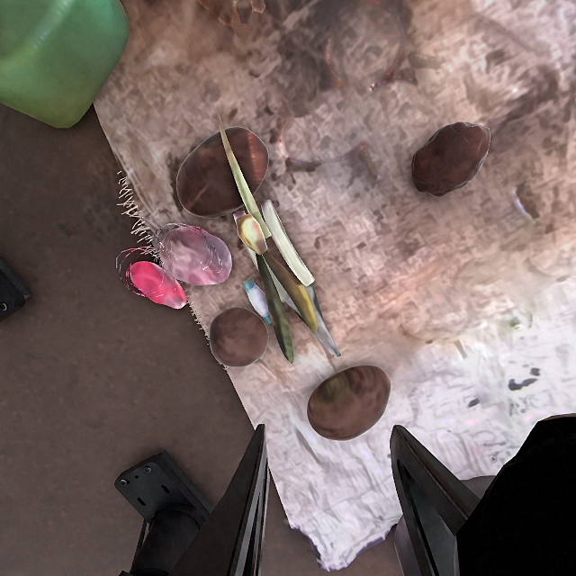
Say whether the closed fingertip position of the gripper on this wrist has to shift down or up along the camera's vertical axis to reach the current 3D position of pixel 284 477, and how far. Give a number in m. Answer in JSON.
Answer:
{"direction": "down", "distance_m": 0.199}

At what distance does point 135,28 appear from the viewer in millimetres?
206

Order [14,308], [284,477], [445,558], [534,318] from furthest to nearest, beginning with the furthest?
[284,477], [534,318], [14,308], [445,558]

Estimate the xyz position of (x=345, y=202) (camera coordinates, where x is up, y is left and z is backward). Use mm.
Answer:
(94, -63, -241)

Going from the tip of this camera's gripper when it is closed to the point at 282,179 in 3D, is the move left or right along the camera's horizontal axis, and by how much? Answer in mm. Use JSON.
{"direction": "left", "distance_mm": 25}

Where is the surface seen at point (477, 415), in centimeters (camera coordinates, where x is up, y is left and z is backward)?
(-17.0, -25.3, -29.1)

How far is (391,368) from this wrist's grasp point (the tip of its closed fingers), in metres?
0.214

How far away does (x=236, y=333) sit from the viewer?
0.228 m

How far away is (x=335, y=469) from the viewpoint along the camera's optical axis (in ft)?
1.003

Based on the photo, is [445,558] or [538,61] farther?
[538,61]

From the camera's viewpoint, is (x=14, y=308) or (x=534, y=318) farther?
(x=534, y=318)

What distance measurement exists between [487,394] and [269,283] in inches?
12.62

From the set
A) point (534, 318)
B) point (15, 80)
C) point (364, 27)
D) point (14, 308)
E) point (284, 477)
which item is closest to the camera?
point (15, 80)

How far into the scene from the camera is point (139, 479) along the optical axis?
0.932 feet

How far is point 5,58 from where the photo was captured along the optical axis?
0.154 metres

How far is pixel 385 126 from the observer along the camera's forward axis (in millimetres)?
223

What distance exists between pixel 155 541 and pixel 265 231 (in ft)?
1.246

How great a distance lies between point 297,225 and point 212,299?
13.1cm

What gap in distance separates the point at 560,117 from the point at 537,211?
88mm

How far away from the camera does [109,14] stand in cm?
18.4

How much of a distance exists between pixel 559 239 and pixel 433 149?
194mm

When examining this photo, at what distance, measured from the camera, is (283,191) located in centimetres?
23.8

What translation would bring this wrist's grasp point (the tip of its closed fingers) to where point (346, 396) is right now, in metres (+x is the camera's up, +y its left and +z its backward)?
(-0.053, -0.047, -0.143)

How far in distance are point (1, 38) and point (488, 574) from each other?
30.4 centimetres

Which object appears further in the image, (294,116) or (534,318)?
(534,318)

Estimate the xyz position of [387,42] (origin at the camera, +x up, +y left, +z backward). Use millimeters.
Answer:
(234, -95, -208)

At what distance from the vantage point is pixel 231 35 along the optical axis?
0.686 feet
